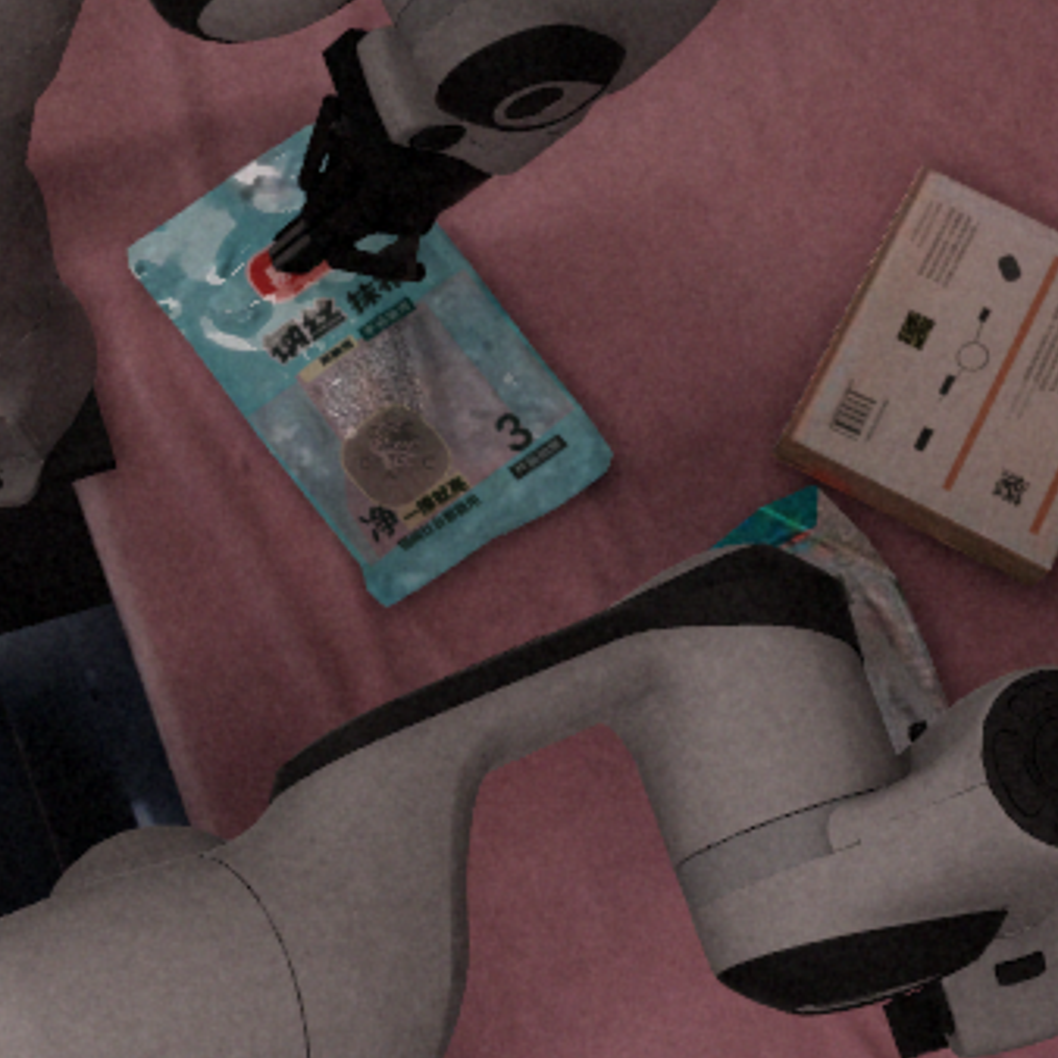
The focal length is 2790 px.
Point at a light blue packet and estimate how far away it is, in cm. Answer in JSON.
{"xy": [449, 433], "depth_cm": 168.8}
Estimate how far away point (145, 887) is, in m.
0.915
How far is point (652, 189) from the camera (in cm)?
174.0
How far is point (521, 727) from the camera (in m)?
1.011
